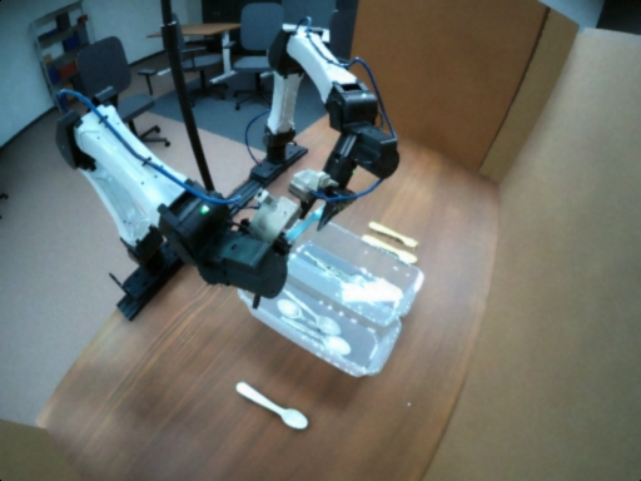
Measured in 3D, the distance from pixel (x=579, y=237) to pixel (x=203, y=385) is 78 centimeters.
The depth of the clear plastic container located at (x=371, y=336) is 58 centimeters.
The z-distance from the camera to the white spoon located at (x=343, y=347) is 55 centimeters.
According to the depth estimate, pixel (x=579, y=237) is 34 centimeters from the camera.
